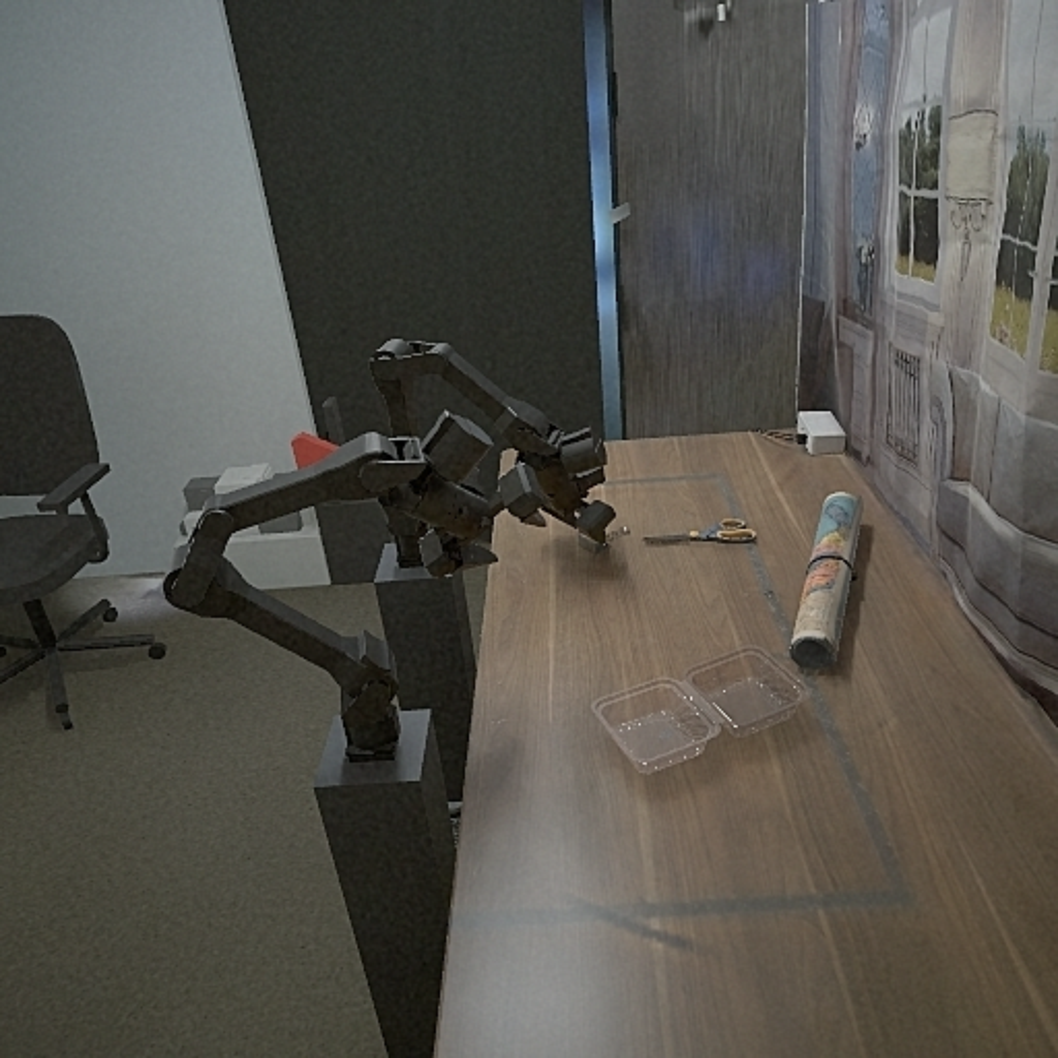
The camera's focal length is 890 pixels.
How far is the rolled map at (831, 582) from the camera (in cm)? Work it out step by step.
Actual size ≈ 6.4 cm
Edges: (806, 576), (848, 586)
Apparent size = sqrt((848 - 806)^2 + (586 - 576)^2) = 43 px
Distance from the camera = focal length * actual size / apparent size = 890 * 6.4 / 43 = 132.5 cm
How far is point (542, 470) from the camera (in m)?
1.467
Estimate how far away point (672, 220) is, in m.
2.906
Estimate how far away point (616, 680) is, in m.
1.290
